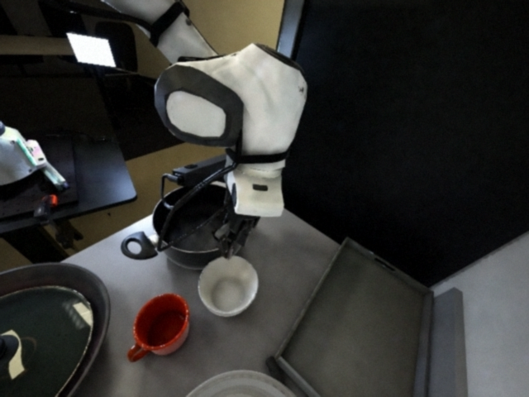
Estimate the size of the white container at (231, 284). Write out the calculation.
True span: about 13.1 cm
Opposite edges: (206, 307), (250, 263)
Span in the image = sqrt((250 - 206)^2 + (307 - 263)^2) = 62 px
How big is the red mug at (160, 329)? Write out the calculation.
True span: about 10.5 cm
Opposite edges: (134, 324), (187, 335)
Span in the image = sqrt((187 - 134)^2 + (335 - 324)^2) = 54 px
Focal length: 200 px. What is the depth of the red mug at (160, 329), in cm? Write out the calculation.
Depth = focal length * true span / span in the image = 200 * 10.5 / 54 = 38.9 cm
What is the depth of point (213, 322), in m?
0.44
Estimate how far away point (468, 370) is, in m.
0.37
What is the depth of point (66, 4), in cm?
22.6
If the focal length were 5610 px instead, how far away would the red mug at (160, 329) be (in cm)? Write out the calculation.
Depth = focal length * true span / span in the image = 5610 * 10.5 / 54 = 1090.8 cm
